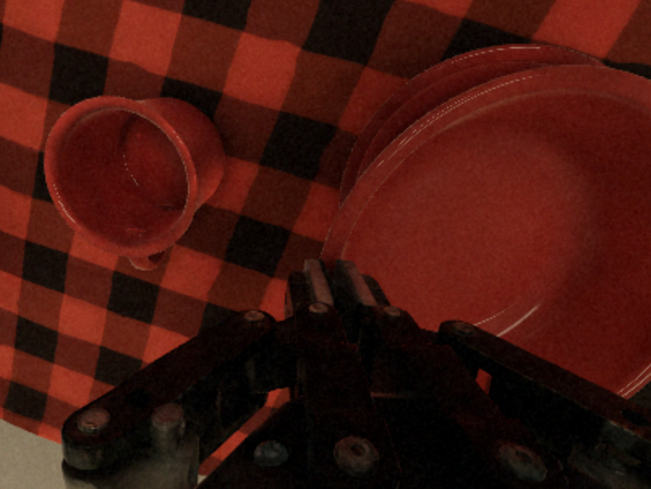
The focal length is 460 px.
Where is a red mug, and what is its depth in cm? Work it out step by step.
Pixel: (106, 193)
Opposite edges: (77, 234), (178, 98)
Size in pixels = sqrt((178 - 77)^2 + (234 - 98)^2) = 169 px
True size ≈ 10.7 cm
Depth = focal length * true size / size in pixels = 460 * 10.7 / 169 = 29.1 cm
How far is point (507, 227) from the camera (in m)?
0.219
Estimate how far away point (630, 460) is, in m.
1.196
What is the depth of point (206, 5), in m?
0.288
